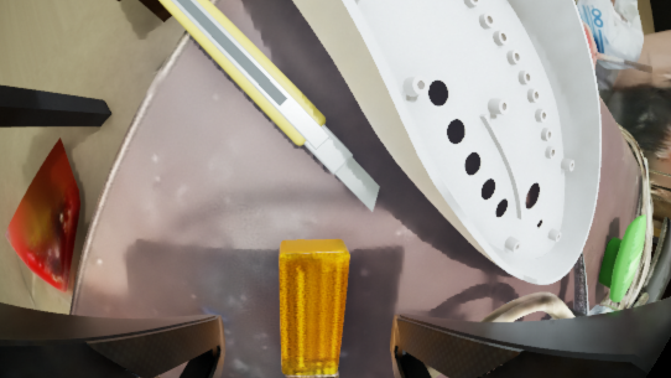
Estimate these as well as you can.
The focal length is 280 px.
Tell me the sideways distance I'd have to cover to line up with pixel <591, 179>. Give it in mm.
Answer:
right 137 mm
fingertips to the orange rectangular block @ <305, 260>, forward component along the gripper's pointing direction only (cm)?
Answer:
roughly 1 cm
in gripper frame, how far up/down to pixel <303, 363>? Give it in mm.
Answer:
down 25 mm
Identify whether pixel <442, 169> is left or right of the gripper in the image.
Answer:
right
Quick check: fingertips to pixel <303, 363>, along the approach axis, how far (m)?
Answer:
roughly 0.02 m
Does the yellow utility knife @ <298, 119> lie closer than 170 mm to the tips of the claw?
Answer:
yep
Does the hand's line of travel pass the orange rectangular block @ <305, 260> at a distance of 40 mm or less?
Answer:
yep
